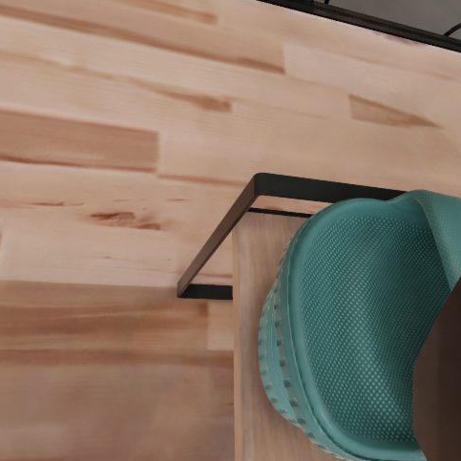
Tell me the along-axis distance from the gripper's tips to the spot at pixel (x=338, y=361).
Still 86 mm.

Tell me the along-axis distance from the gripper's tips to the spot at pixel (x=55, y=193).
Still 285 mm.

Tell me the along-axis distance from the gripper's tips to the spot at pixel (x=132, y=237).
Still 292 mm.

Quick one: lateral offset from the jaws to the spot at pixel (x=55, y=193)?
Roughly 149 mm to the left for the spot at pixel (x=55, y=193).

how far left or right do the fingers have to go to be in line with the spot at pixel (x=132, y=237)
From here, 96 mm to the left.

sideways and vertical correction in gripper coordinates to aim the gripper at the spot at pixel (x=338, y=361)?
To center the spot at pixel (x=338, y=361) on the tool axis, the gripper moves 34 mm to the right and 24 mm down.

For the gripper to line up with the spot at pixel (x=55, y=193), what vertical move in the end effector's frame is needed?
Just 29 mm up.

